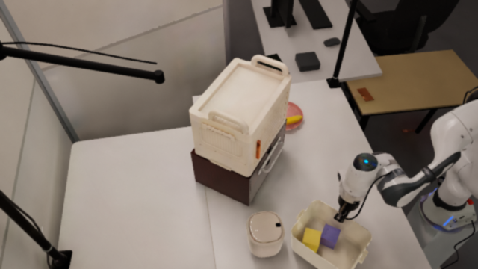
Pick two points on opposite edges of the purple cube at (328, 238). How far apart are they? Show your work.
Physical size ≈ 8.2 cm
Edges: (325, 246), (333, 227)
Apparent size = √((333 - 325)² + (246 - 227)²) = 21 px
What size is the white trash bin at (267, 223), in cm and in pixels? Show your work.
Physical size ≈ 17.0 cm
Edges: (265, 211), (265, 256)
Apparent size = 256 - 211 = 45 px
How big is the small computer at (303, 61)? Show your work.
Physical size ≈ 12.8 cm
Edges: (296, 63), (318, 60)
Apparent size = √((318 - 296)² + (63 - 60)²) = 22 px
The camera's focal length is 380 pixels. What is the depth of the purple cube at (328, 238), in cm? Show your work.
Distance = focal length · physical size / apparent size = 380 · 8.2 / 21 = 148.4 cm
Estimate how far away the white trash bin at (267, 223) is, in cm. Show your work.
Distance = focal length · physical size / apparent size = 380 · 17.0 / 45 = 143.6 cm
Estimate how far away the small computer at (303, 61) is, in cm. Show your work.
Distance = focal length · physical size / apparent size = 380 · 12.8 / 22 = 221.1 cm
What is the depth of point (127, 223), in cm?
154.7
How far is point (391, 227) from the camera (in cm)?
152.5
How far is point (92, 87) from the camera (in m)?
1.912
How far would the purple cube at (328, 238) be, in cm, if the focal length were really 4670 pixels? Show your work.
Distance = focal length · physical size / apparent size = 4670 · 8.2 / 21 = 1823.5 cm
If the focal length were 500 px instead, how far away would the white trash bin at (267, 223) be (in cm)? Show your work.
Distance = focal length · physical size / apparent size = 500 · 17.0 / 45 = 188.9 cm
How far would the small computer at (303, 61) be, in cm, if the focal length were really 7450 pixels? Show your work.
Distance = focal length · physical size / apparent size = 7450 · 12.8 / 22 = 4334.5 cm
